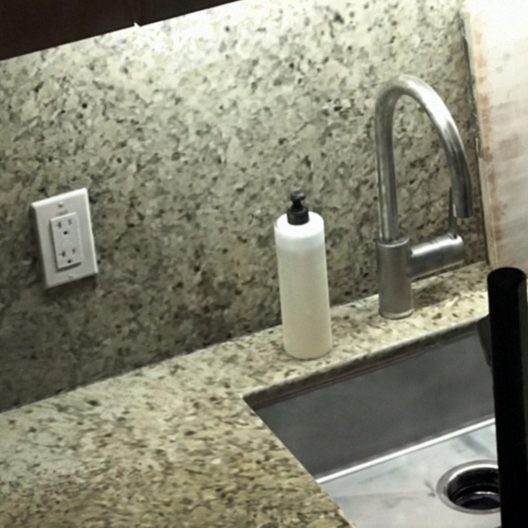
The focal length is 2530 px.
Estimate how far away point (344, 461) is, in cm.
312.9
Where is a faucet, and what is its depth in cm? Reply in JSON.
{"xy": [409, 263], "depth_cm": 313.1}
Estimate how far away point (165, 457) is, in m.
2.912
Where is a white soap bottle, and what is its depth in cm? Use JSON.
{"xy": [310, 260], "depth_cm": 302.0}
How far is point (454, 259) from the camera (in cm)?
316.1
